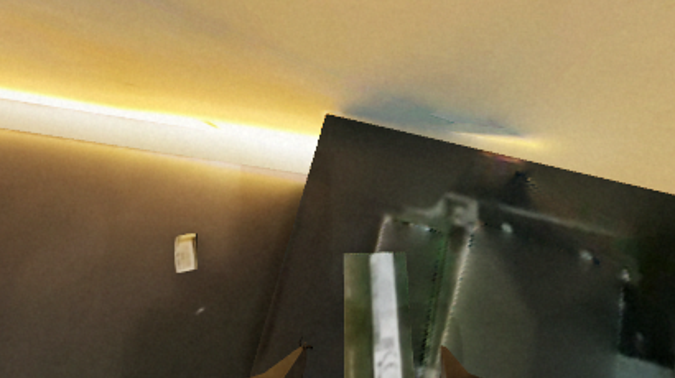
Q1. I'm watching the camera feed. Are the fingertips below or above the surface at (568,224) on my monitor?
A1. below

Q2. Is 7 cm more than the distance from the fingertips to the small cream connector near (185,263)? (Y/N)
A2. N

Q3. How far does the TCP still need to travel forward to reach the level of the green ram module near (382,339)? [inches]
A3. 0.7

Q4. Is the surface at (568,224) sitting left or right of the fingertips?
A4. right

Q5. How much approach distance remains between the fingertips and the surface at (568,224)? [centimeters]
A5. 3.8

